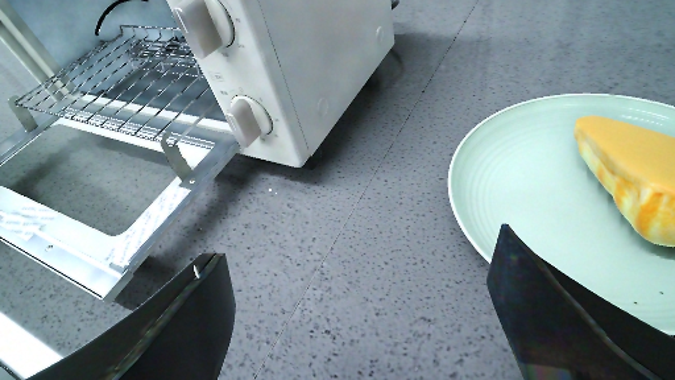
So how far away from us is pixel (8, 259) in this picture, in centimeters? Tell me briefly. That's 35.1 centimeters.
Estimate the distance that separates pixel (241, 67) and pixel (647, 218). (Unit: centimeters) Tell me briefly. approx 25.9 centimeters
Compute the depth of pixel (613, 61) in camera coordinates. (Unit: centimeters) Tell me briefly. Around 36.9 centimeters.
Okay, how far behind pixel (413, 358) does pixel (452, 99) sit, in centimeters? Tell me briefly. Depth difference is 15.4 centimeters.
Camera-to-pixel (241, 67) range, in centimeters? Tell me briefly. About 25.5 centimeters.
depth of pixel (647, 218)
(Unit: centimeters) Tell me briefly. 21.1 centimeters or so.
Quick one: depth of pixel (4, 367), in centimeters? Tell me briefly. Close to 27.5 centimeters.
